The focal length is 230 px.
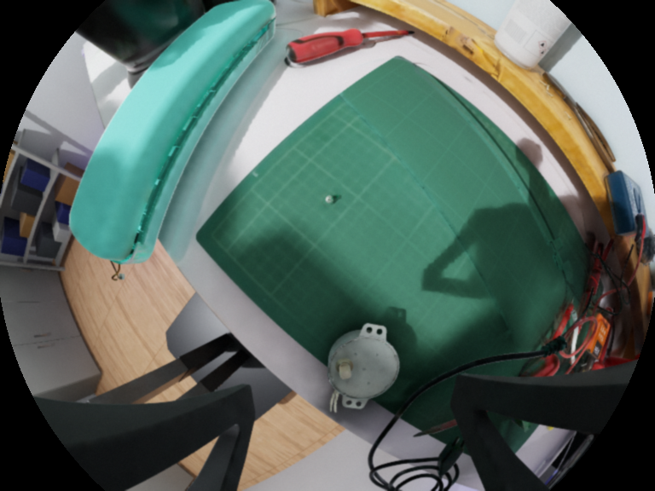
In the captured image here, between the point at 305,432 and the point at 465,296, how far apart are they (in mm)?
1382

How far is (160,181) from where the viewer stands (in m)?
0.149

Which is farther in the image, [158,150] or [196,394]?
[196,394]

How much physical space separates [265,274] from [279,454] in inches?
61.65

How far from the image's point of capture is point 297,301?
16.5 centimetres

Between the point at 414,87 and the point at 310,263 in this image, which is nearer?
the point at 310,263

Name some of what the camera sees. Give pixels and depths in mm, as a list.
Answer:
- teal housing [211,37]: 134 mm
- black power cord [452,453]: 128 mm
- red screwdriver [333,42]: 179 mm
- grey motor [362,360]: 138 mm

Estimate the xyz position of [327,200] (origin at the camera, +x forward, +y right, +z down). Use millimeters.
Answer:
(172, 0, -34)

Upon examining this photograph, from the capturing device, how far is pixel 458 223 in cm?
17.1

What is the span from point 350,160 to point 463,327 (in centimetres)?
17.0

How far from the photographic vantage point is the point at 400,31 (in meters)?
0.201

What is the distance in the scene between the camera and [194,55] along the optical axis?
0.425ft

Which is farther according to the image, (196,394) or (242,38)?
(196,394)

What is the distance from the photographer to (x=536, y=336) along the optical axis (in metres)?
0.154

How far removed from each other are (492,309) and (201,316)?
103.8 cm

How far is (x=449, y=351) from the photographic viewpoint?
0.157 metres

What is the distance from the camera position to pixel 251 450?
0.995 metres

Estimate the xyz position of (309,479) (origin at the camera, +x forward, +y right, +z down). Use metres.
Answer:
(0.754, -0.098, 1.248)
